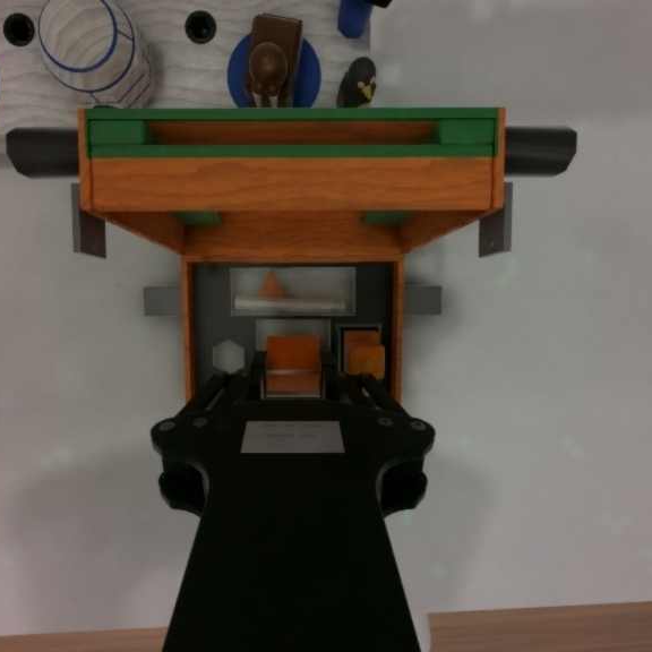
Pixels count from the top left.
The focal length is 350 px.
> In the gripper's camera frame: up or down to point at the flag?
Up
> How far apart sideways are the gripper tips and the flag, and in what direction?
1.5 centimeters to the left
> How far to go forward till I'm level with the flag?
2.6 centimeters
